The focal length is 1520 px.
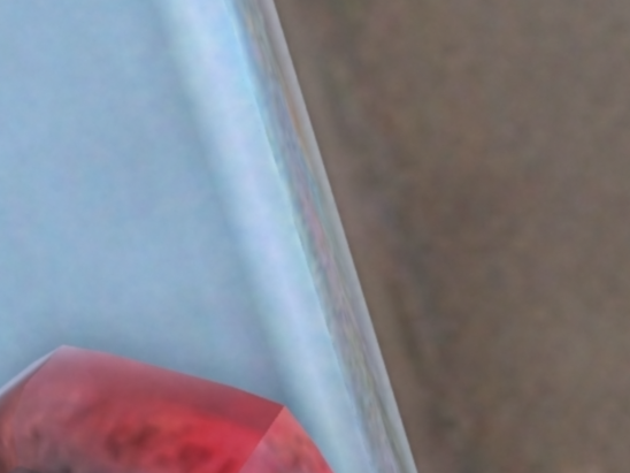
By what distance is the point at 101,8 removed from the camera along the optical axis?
106mm

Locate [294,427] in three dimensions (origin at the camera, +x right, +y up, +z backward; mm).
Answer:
(-1, -13, -101)

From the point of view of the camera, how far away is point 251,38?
0.108 metres

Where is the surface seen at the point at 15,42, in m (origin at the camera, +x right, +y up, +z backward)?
(-0.022, 0.014, -0.109)

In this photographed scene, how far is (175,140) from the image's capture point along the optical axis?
110 millimetres

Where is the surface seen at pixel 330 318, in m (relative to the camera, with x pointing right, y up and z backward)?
(0.001, -0.006, -0.115)

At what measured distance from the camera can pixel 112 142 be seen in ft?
0.364

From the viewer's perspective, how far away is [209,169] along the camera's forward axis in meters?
0.110

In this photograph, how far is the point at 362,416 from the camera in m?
0.119

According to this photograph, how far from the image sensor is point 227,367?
11.8 centimetres

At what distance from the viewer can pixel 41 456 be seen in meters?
0.099

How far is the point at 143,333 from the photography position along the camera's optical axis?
118 mm
